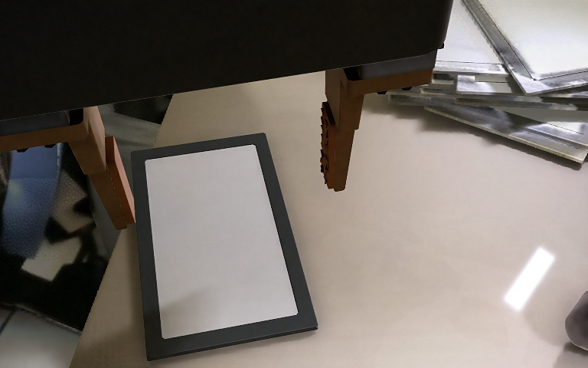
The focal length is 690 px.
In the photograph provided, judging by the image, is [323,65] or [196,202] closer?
[323,65]

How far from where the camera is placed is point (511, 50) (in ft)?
1.148

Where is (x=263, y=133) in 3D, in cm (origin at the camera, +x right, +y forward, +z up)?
(-1.5, 34.5, 2.6)

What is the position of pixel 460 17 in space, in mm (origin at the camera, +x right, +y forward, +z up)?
(90, 374, 90)

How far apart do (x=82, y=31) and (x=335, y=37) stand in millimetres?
66

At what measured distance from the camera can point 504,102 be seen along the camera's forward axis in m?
0.347

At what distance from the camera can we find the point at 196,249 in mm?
296

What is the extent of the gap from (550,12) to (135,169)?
0.772 ft

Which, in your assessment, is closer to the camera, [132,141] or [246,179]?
[246,179]

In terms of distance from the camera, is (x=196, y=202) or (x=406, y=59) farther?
(x=196, y=202)

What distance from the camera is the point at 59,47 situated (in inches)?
6.76

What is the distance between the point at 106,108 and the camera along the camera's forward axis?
0.914m

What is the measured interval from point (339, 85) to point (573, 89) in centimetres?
17.1

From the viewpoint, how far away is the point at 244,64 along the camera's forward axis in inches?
7.39

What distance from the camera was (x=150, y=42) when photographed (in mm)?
176

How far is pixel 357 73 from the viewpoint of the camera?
0.683 feet

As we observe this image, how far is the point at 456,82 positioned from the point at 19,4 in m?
0.233

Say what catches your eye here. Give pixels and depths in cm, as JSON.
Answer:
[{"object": "silvery grey panel", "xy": [500, 83], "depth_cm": 34.0}, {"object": "rectangular panel", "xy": [228, 220], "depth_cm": 30.7}]
